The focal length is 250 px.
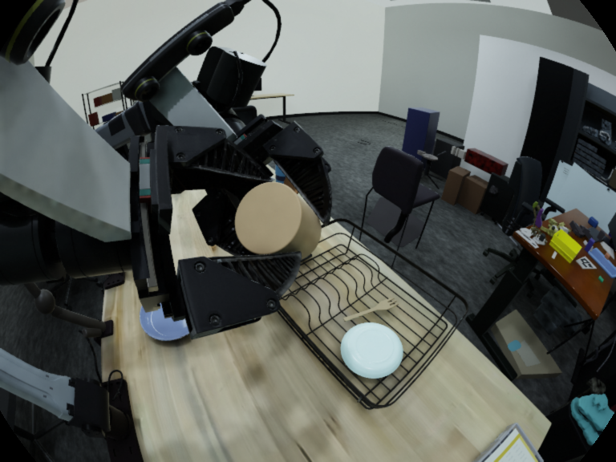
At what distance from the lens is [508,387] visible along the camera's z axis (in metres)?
0.32

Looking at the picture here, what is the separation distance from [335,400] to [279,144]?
0.41m

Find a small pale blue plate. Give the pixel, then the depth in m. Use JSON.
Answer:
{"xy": [372, 350], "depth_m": 0.406}

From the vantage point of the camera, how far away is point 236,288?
130mm

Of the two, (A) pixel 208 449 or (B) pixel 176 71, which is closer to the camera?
(B) pixel 176 71

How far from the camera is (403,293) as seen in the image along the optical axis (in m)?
0.56

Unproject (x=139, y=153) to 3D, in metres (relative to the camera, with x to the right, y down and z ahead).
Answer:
(-0.107, -0.049, 0.126)

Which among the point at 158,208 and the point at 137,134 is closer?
the point at 158,208

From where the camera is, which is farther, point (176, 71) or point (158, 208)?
point (176, 71)

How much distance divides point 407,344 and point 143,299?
492mm

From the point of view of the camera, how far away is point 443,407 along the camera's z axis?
1.060 feet

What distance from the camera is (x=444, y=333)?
460mm

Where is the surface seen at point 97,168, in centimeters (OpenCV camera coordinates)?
(-9.4, -2.8, 7.9)

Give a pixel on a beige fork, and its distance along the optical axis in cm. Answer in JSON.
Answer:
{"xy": [383, 304], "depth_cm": 50.6}

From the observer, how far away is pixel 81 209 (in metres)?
0.06

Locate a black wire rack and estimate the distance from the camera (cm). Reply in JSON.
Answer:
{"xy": [407, 260], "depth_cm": 52.4}

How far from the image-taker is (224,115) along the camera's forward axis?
26.4cm

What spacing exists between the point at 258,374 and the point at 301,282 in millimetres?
250

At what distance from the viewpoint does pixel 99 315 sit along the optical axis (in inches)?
50.85

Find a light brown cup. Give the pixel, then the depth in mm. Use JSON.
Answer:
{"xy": [280, 213], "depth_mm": 181}

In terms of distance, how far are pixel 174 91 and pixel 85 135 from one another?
0.15m
